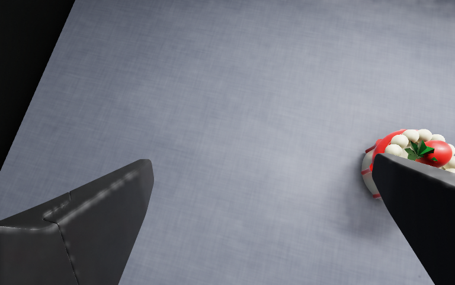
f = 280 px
How far are you from the spot at (106,34)? Measure from the fingertips.
(A) 29 centimetres
(B) 53 centimetres
Answer: (A)
Q: fingertip offset to the spot at (66,169) in gripper frame?
(A) left: 17 centimetres, up: 8 centimetres and forward: 14 centimetres
(B) right: 17 centimetres, up: 8 centimetres and forward: 14 centimetres
(C) right: 17 centimetres, down: 8 centimetres and forward: 14 centimetres
(D) left: 17 centimetres, down: 8 centimetres and forward: 14 centimetres
Answer: (D)
Relative move from jaws to the spot at (89,30)?
(A) left: 17 centimetres, up: 4 centimetres and forward: 24 centimetres
(B) right: 17 centimetres, up: 4 centimetres and forward: 24 centimetres
(C) right: 17 centimetres, down: 4 centimetres and forward: 24 centimetres
(D) left: 17 centimetres, down: 4 centimetres and forward: 24 centimetres
Answer: (A)
